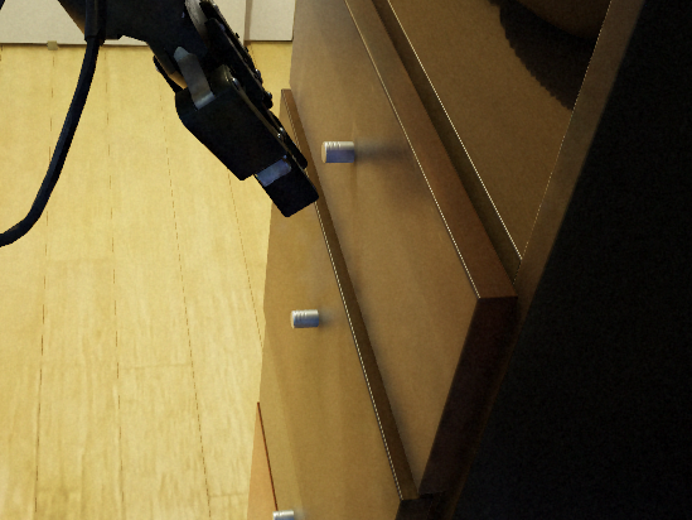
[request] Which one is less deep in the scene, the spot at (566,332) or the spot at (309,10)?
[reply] The spot at (566,332)
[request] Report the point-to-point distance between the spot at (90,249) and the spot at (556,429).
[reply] 1675 millimetres
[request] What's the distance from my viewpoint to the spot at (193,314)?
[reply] 1818 millimetres
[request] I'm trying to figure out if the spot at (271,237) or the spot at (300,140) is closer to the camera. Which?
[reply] The spot at (300,140)
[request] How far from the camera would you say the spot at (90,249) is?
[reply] 1925 millimetres
